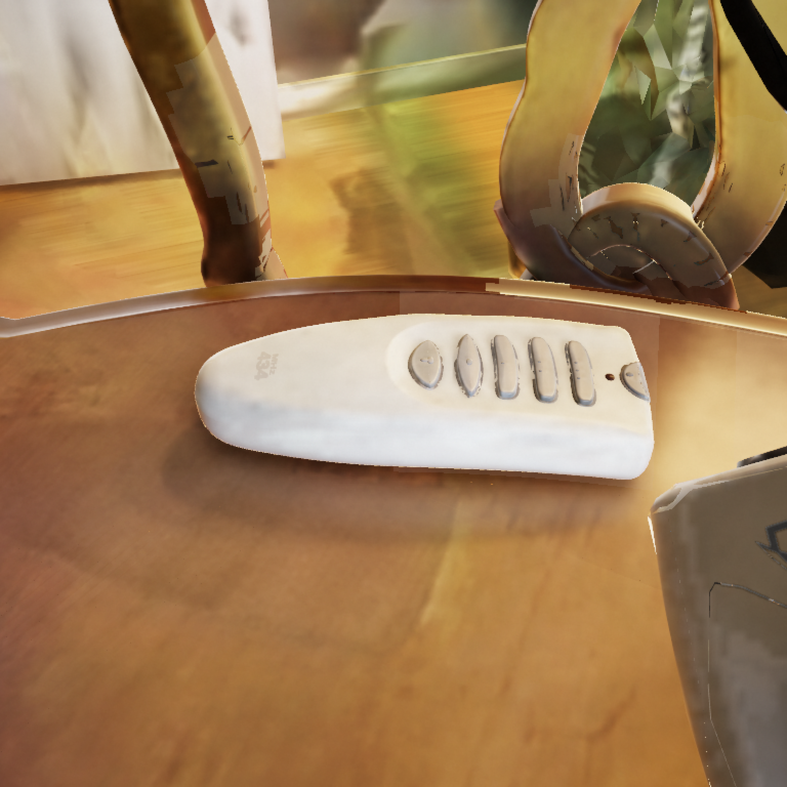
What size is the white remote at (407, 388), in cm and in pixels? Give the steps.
Physical size ~ 12.9 cm
Endpoints: (196, 376), (650, 402)
Size in pixels = sqrt((650 - 196)**2 + (402 - 376)**2) = 455 px
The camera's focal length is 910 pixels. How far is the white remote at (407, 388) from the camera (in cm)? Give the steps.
Distance = focal length * physical size / size in pixels = 910 * 12.9 / 455 = 25.8 cm
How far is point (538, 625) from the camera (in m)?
0.23
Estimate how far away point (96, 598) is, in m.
0.24
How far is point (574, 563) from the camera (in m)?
0.24
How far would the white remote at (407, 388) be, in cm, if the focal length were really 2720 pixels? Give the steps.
Distance = focal length * physical size / size in pixels = 2720 * 12.9 / 455 = 77.1 cm
